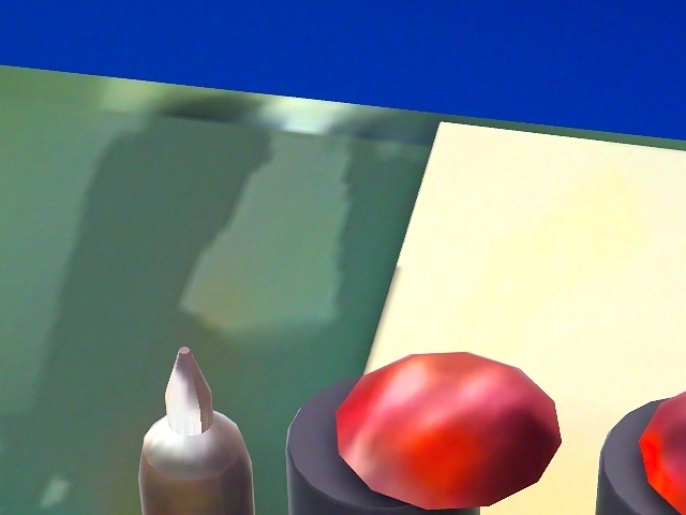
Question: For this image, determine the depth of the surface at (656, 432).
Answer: 766mm

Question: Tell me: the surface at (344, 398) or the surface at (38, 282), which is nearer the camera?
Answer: the surface at (344, 398)

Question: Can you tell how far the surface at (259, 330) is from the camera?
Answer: 1004mm

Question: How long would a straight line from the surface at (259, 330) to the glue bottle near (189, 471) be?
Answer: 187mm

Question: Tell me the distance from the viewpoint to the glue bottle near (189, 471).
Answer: 825mm

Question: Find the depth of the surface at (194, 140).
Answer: 1122mm

